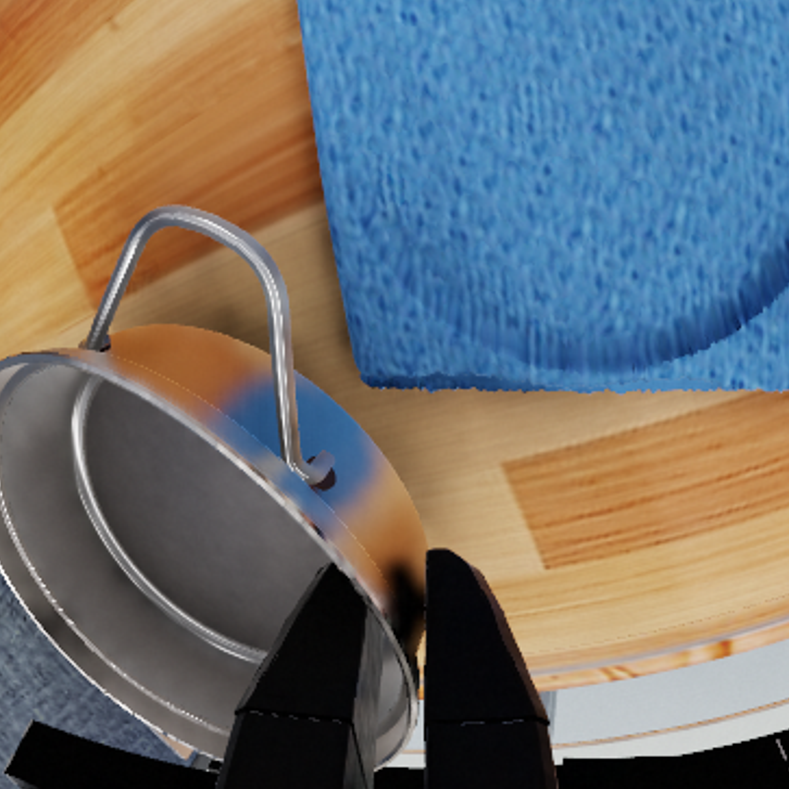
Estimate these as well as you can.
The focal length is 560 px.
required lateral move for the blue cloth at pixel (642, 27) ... Right
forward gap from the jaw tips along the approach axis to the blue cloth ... 0.027 meters
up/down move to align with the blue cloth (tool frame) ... 0.094 meters up
